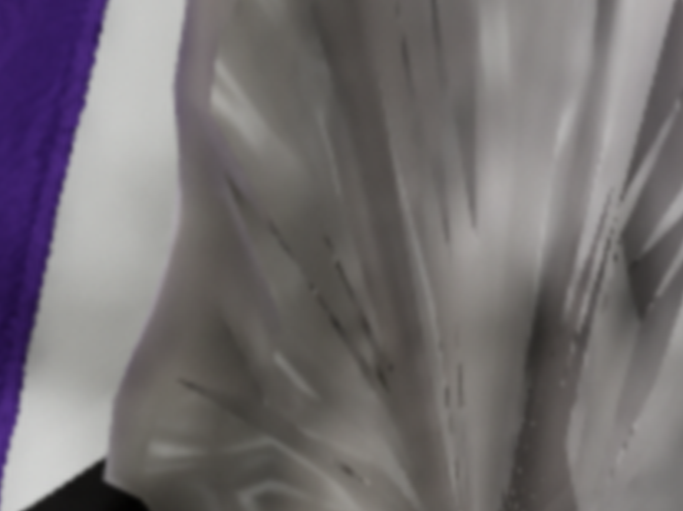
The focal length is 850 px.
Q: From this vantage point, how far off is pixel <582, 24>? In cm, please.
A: 7.0 cm
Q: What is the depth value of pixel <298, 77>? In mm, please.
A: 74 mm
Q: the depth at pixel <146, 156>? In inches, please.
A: 5.6 in
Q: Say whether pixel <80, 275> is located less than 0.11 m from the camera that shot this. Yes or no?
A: No
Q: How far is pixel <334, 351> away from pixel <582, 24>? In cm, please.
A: 3.6 cm
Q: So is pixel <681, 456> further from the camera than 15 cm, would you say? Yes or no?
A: No
